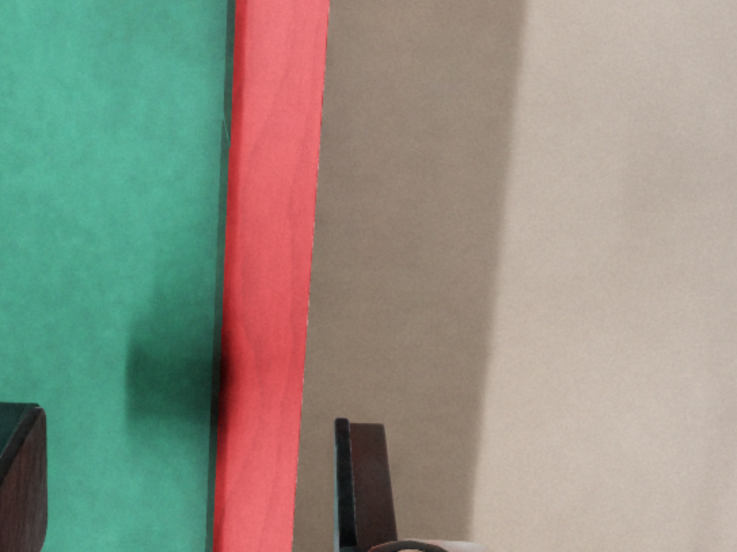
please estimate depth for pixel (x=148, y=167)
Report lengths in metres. around 0.177 metres
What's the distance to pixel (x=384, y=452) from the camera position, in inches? around 6.1 inches
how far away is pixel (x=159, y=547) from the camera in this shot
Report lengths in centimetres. around 19.7 centimetres
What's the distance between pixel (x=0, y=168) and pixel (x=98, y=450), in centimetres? around 5.1 centimetres
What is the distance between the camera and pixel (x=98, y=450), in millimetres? around 191 millimetres
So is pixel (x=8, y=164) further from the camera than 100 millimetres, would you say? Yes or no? yes
